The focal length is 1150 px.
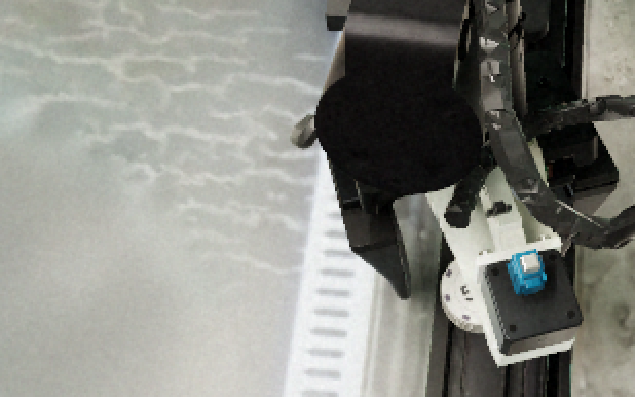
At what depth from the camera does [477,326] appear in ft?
1.885

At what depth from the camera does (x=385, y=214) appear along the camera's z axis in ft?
1.663

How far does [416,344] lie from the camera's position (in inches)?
23.00

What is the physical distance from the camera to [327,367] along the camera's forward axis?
584 millimetres

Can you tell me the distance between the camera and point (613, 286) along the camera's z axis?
1.937 feet

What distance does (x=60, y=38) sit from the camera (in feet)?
2.272

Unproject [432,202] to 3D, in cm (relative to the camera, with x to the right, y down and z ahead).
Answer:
(4.7, 0.2, 47.0)

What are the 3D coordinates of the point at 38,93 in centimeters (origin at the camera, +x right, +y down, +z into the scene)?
(-16.6, -6.2, 67.6)

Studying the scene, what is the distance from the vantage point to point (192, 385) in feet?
1.925

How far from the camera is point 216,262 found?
61.6cm

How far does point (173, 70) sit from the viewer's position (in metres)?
0.673

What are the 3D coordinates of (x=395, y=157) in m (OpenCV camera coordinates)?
(0.026, -0.014, 0.390)
